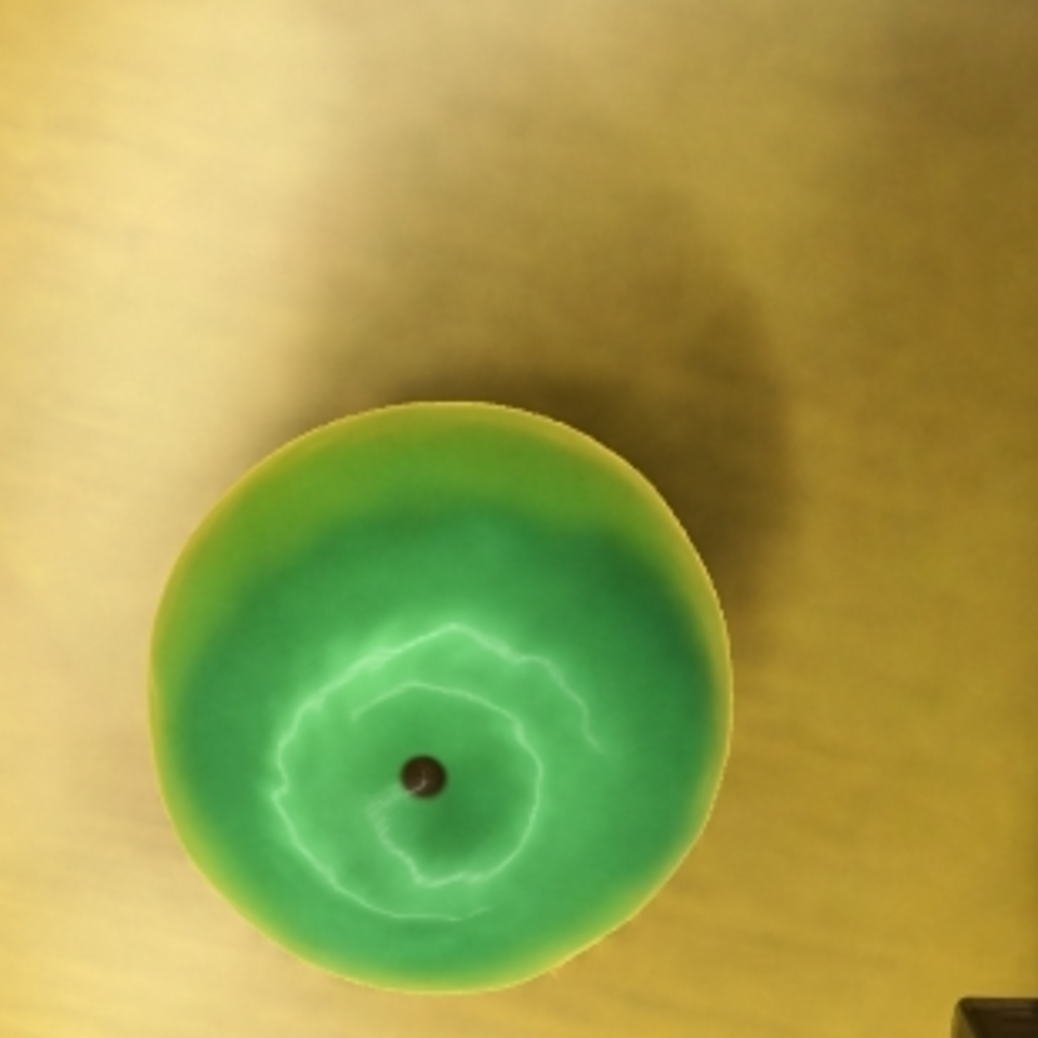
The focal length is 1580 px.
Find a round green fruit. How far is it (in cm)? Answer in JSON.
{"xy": [416, 761], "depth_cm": 18.6}
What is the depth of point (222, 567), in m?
0.187
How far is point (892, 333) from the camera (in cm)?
23.4
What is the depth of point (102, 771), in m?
0.256
